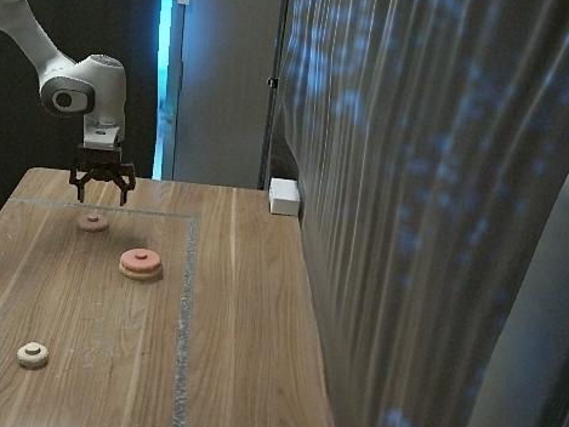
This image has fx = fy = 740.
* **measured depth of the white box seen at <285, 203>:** 1.94 m
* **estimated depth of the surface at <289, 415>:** 1.24 m
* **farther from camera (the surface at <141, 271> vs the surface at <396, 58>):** the surface at <141, 271>
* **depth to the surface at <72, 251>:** 1.63 m
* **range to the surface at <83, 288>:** 1.50 m
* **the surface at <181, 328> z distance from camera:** 1.42 m
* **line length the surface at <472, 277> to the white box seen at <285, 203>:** 1.30 m
